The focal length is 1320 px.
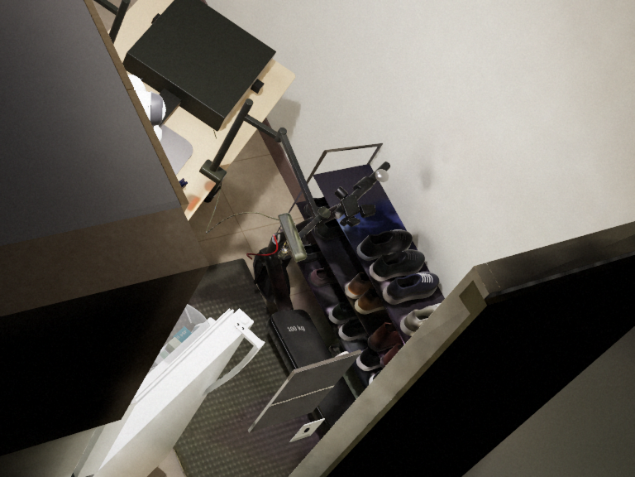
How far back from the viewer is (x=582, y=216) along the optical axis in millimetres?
4410

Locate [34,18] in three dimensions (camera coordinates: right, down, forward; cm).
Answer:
(-59.2, -45.9, 275.9)

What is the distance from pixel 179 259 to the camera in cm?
257.0

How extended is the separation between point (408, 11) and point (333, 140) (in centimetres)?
80.8

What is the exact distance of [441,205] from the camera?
16.568 feet

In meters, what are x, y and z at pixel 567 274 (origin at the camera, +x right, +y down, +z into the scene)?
(0.657, 0.094, 3.468)

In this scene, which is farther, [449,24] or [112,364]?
[449,24]

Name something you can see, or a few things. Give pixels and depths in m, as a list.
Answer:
- cabinet door [90, 3]: 2.836 m
- black shoe [402, 262]: 5.043 m
- dark trainer [430, 282]: 5.060 m

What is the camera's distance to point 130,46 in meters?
5.086

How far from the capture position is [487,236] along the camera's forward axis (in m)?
4.856

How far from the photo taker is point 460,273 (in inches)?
198.47

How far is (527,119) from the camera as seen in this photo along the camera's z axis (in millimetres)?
4539

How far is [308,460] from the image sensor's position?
4.268m

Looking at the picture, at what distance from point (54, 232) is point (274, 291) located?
286.5 centimetres

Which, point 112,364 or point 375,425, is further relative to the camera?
point 375,425

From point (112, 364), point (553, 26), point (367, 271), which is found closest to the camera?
point (112, 364)

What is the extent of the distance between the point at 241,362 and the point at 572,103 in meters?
1.373

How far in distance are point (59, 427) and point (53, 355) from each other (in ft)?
1.412
